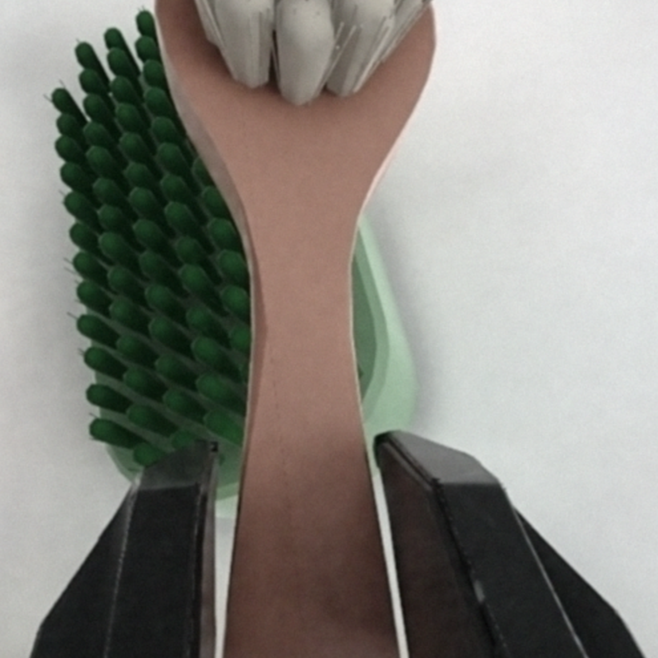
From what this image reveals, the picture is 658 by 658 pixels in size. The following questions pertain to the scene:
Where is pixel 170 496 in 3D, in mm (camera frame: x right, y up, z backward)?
(-16, -17, -78)

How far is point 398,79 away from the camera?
4.43 inches

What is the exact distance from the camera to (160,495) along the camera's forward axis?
0.08m

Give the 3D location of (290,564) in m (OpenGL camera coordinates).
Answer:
(-0.005, -0.029, -0.096)

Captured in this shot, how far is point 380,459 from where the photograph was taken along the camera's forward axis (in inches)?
4.25

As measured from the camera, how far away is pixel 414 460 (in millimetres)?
92

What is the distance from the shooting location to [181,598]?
6.5 cm

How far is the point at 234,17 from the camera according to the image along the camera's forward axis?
9.2 centimetres

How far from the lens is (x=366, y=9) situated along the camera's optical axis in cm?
9.1

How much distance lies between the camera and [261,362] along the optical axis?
0.10m

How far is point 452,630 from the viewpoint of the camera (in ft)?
0.23

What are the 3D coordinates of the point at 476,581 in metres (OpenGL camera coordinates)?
(0.012, -0.021, -0.069)
